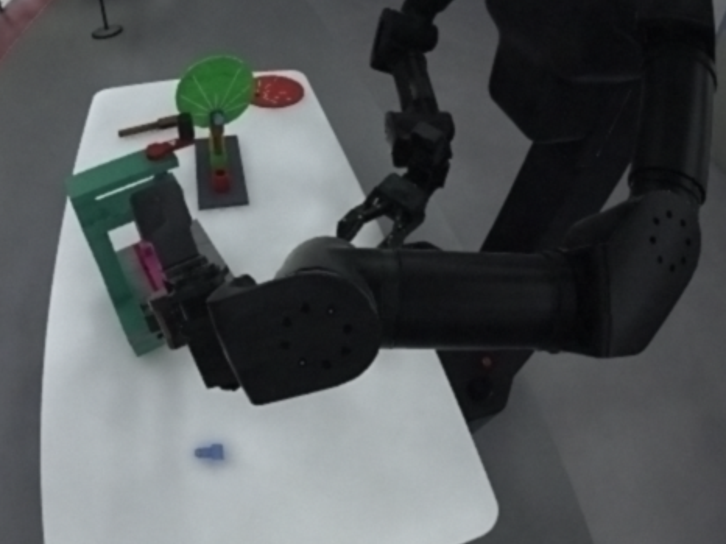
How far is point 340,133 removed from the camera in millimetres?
2305

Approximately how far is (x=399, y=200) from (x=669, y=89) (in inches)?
17.08

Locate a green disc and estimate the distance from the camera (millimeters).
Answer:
(195, 95), 679 millimeters

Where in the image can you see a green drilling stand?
(109, 176)

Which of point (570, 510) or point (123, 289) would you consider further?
point (570, 510)

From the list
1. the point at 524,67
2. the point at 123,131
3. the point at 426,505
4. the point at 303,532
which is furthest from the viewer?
the point at 123,131

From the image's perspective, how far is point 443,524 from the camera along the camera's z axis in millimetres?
513

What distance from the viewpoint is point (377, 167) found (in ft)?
7.11

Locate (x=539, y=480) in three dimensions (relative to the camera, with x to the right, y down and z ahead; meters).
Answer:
(0.618, 0.717, 1.320)

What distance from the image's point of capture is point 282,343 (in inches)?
10.03

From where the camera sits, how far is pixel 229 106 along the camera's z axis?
0.74 m

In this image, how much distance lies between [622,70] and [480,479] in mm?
615

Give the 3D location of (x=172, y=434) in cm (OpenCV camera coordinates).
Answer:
(-24.8, 22.2, 52.1)

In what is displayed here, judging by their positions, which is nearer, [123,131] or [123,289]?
[123,289]

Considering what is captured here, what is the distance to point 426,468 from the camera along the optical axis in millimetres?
559

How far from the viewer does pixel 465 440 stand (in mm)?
593

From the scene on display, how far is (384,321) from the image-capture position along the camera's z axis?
294 mm

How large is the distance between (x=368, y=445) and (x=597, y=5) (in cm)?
64.5

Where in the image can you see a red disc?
(292, 92)

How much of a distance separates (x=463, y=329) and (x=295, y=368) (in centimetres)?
11.8
